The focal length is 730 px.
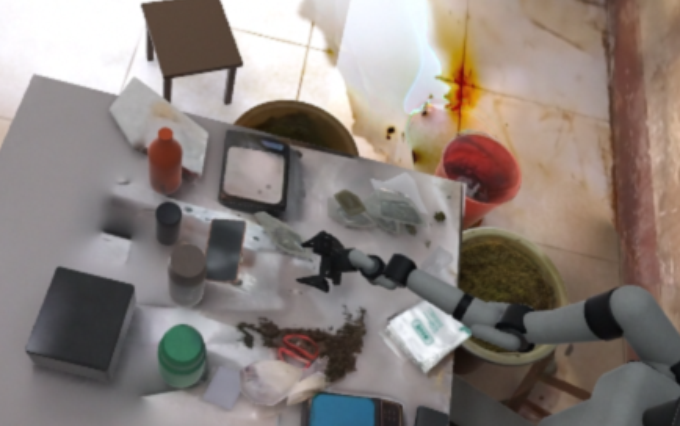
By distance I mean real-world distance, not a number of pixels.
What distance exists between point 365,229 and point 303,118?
44.9 centimetres

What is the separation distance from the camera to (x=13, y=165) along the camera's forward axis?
5.866 feet

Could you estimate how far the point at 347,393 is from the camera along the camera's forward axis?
5.663 ft

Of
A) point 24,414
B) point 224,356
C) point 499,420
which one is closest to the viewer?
point 24,414

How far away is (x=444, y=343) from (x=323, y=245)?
392 mm

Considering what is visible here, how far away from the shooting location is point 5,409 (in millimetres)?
1536

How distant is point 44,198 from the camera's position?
5.802ft

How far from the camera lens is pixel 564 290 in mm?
2080

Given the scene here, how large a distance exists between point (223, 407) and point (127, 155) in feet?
2.278

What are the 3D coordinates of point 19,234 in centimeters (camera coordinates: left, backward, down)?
(77.1, -171.4, 5.1)

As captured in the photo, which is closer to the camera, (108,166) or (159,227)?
(159,227)

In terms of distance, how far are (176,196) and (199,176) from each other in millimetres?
81

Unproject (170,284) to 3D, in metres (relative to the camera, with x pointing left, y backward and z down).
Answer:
(0.386, -1.644, 0.162)

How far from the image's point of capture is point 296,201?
1.924 meters

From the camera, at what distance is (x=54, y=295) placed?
61.38 inches

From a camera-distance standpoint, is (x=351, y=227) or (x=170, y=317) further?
(x=351, y=227)

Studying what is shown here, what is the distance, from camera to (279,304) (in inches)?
70.30
